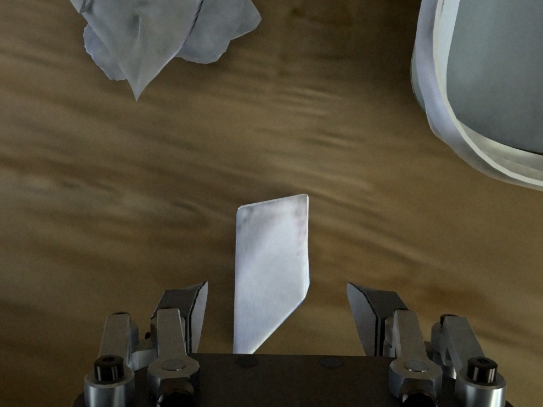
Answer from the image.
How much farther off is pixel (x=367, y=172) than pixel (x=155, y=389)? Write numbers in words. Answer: twenty-two centimetres
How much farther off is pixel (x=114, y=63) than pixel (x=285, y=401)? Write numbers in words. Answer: eighteen centimetres
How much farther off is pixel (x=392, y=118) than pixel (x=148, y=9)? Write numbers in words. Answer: eleven centimetres
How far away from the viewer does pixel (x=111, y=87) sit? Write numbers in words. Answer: thirty-three centimetres
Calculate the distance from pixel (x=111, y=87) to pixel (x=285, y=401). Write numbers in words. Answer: twenty-six centimetres
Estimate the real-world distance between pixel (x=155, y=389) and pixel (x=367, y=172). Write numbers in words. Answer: twenty-four centimetres
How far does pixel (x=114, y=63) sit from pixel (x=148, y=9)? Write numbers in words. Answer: eight centimetres
